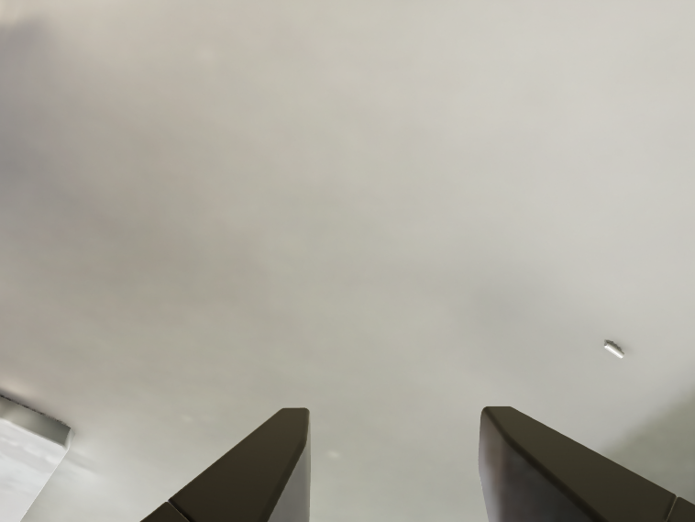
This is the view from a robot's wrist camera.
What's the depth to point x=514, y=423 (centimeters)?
Close to 9.7 cm.
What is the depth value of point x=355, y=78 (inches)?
Close to 9.3 in.
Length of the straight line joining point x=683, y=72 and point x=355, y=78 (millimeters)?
About 99 mm, straight-line.
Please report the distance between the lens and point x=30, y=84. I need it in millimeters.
The camera is 253 mm from point x=30, y=84.
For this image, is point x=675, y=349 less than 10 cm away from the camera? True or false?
false
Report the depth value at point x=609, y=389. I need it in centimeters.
32.4 cm or so.
